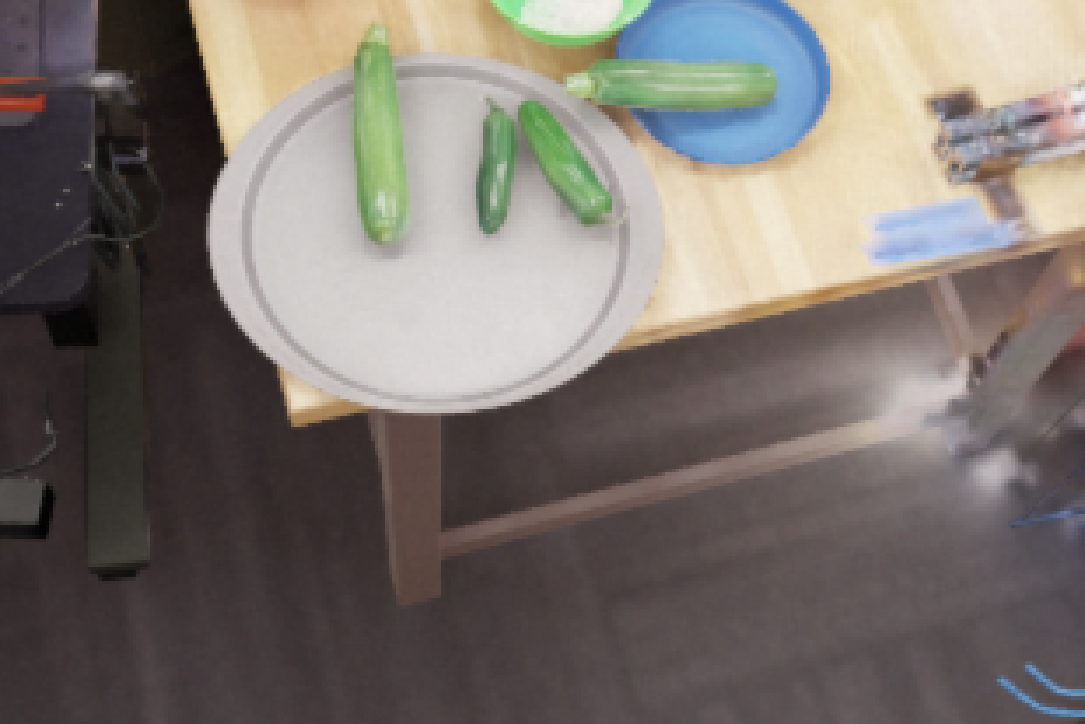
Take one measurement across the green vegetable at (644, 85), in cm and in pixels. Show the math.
True size ≈ 17.9 cm
Edge pixels: (567, 85), (776, 85)
Size in pixels = 776 − 567 = 209 px
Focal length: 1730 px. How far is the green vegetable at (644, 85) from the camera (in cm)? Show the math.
Distance = focal length × true size ÷ size in pixels = 1730 × 17.9 ÷ 209 = 148.2 cm
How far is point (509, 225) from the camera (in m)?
1.409
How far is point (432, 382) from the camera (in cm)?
134.0
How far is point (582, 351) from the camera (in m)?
1.360
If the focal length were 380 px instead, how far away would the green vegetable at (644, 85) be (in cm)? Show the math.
Distance = focal length × true size ÷ size in pixels = 380 × 17.9 ÷ 209 = 32.5 cm
